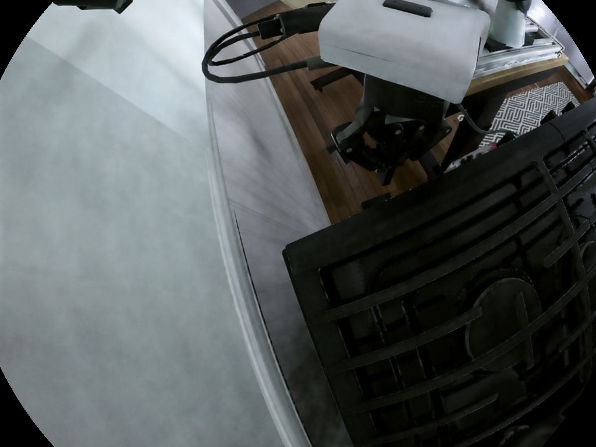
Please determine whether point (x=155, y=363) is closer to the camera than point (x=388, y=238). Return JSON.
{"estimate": true}

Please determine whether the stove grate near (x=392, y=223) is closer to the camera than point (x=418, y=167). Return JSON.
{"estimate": true}

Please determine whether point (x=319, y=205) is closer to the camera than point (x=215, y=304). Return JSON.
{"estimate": false}

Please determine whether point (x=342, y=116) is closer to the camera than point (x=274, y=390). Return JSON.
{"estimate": false}

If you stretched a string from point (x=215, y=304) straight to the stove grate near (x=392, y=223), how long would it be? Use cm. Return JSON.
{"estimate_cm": 18.9}

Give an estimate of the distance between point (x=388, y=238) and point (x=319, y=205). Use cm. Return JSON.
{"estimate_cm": 86.4}

